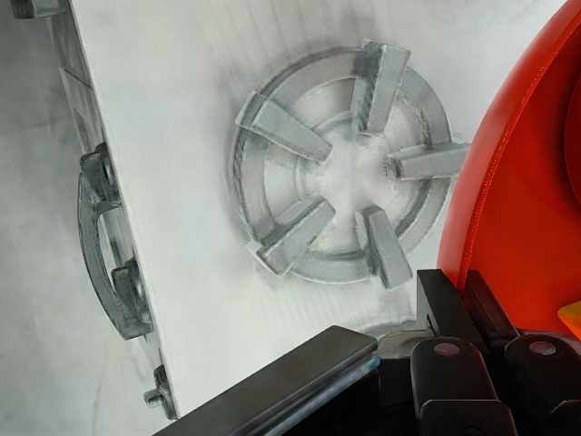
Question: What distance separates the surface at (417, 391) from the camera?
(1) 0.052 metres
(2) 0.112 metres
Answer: 2

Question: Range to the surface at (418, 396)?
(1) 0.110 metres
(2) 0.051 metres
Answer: 1

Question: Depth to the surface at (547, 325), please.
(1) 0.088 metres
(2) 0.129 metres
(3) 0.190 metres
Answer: 3

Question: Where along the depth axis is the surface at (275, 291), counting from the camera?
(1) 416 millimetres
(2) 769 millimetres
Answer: 1

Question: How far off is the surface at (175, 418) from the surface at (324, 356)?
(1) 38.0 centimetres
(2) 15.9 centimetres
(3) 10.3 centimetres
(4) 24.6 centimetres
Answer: 1

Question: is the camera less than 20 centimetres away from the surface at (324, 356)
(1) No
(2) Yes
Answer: 2

